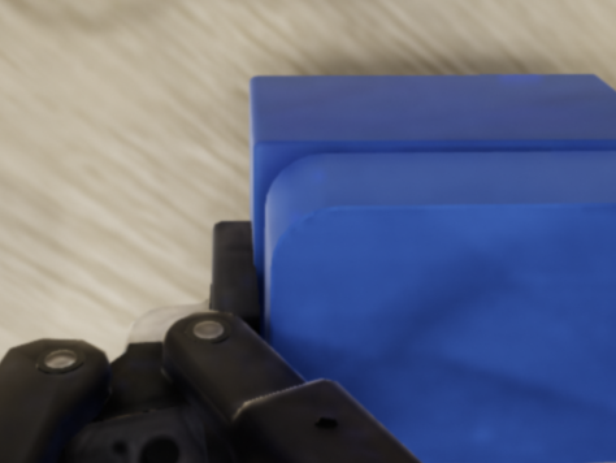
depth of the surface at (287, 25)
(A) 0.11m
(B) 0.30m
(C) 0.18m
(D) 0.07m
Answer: (C)
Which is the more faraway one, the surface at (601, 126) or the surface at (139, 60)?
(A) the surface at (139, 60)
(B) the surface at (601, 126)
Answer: (A)
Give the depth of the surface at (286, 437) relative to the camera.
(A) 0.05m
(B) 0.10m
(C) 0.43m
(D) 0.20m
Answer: (B)
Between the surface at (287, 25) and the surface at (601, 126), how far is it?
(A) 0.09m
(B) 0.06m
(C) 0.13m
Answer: (B)
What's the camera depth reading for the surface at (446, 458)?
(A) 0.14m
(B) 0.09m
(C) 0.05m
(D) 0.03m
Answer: (A)
